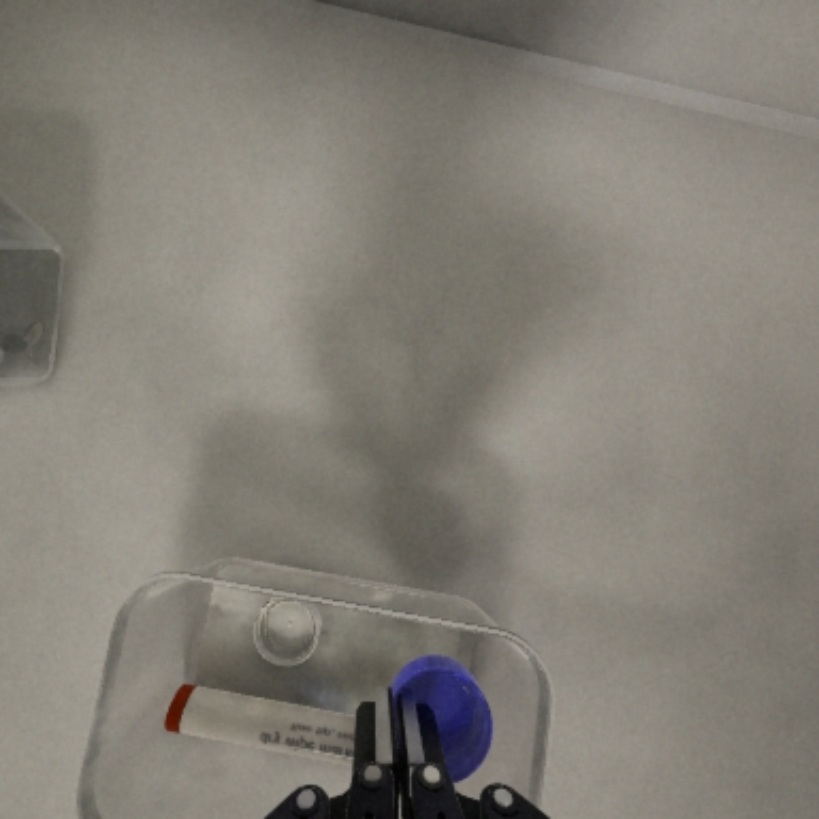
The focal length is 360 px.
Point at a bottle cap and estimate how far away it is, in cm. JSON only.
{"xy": [297, 625], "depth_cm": 18.5}
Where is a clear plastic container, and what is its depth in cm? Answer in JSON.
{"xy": [13, 280], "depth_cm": 17.3}
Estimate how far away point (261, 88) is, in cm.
22.0
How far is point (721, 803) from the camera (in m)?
0.177
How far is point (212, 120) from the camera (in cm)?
21.9
